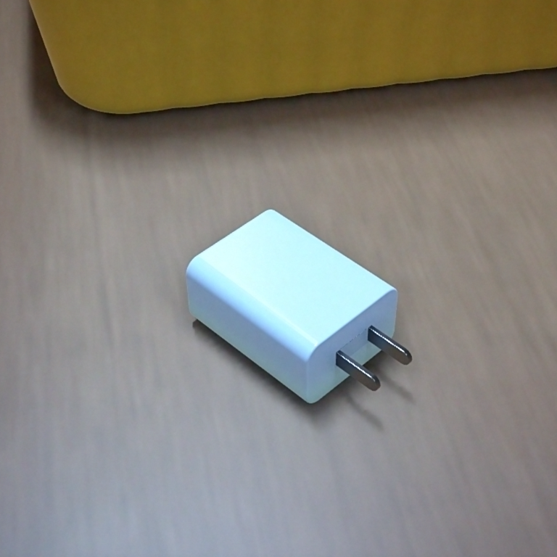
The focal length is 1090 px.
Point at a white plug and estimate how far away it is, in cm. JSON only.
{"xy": [301, 283], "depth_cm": 29.6}
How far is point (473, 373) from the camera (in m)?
0.304
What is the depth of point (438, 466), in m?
0.281
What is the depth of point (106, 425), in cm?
29.2
